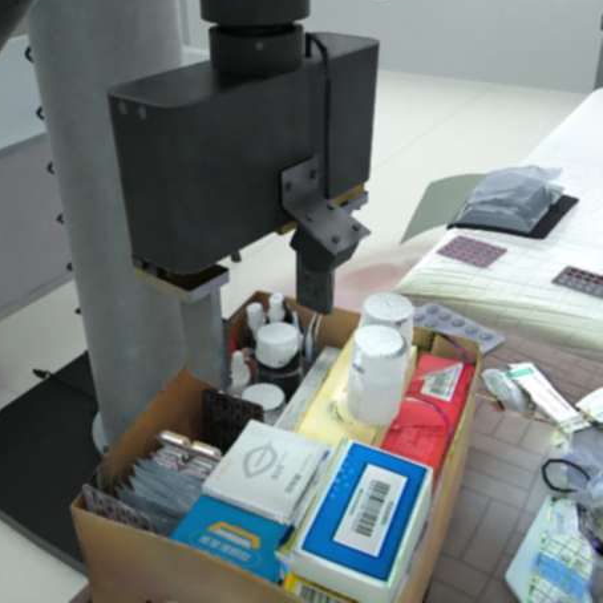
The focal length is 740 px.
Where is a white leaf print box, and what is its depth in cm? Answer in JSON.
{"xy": [271, 478], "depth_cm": 47.3}
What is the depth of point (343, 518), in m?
0.429
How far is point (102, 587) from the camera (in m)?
0.471
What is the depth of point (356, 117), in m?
0.369
